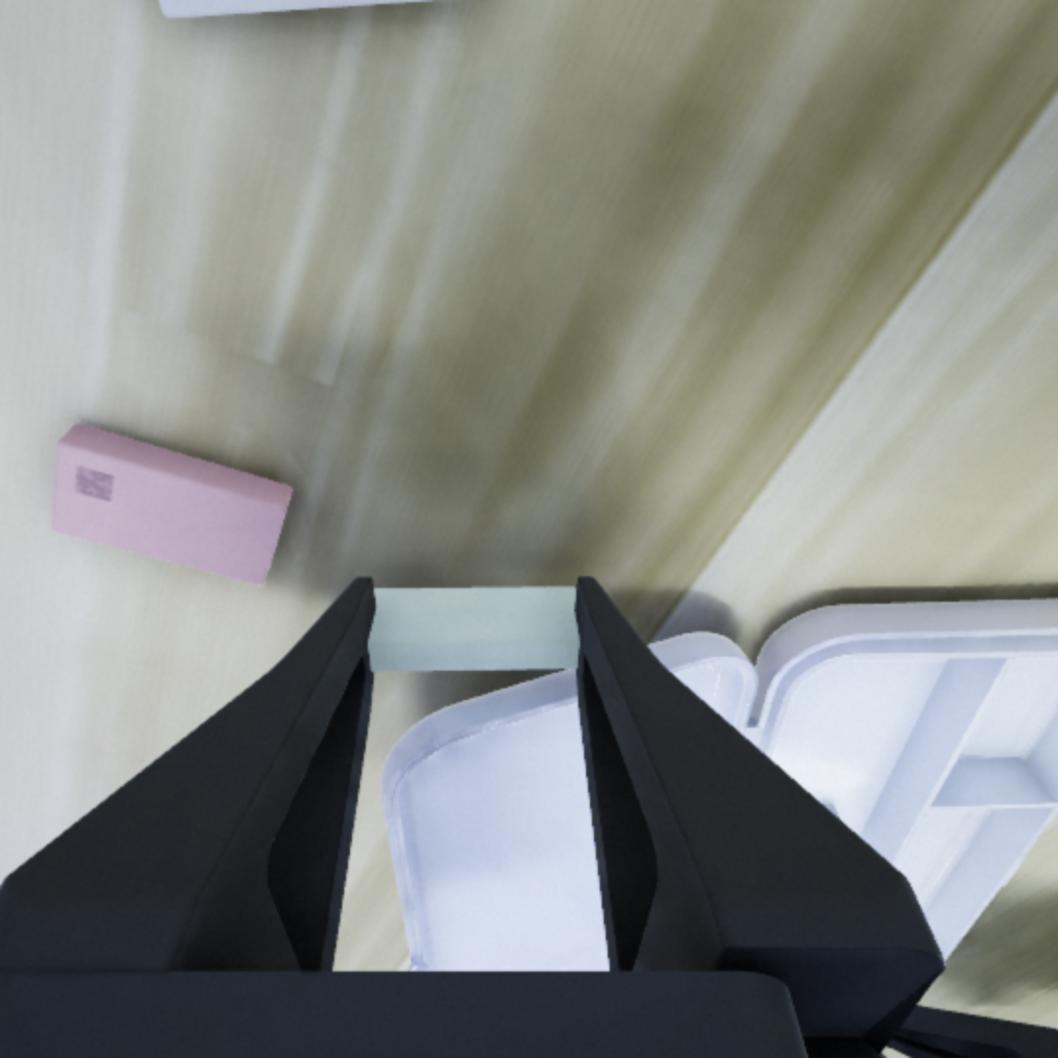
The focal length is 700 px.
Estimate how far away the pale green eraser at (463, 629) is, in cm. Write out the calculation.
Real size ≈ 3.9 cm
Edge pixels: (371, 630), (577, 628)
Apparent size = √((577 - 371)² + (630 - 628)²) = 206 px
Depth = focal length · real size / apparent size = 700 · 3.9 / 206 = 13.3 cm
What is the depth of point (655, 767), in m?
0.079
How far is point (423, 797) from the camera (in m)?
0.162
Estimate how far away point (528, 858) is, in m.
0.196
